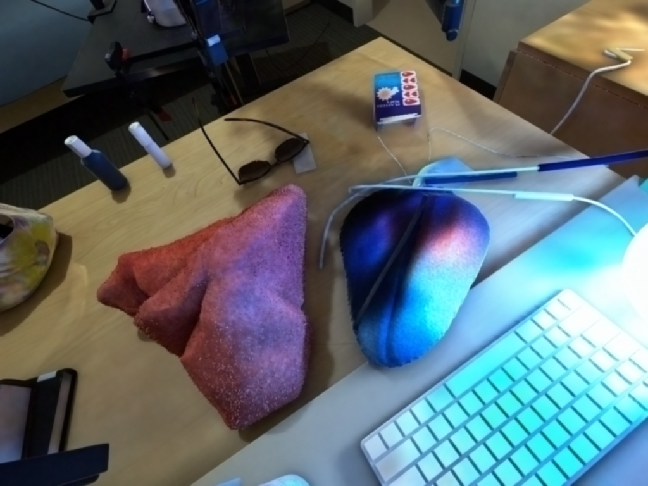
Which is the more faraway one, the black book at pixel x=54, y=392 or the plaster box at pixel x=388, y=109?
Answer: plaster box
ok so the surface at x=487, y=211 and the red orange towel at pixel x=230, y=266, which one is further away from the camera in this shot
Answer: surface at x=487, y=211
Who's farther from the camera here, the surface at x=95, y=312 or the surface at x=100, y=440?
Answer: surface at x=95, y=312
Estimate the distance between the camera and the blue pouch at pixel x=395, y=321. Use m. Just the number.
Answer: 0.313
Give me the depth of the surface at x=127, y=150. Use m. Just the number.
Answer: 1.864
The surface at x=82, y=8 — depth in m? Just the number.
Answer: 1.459
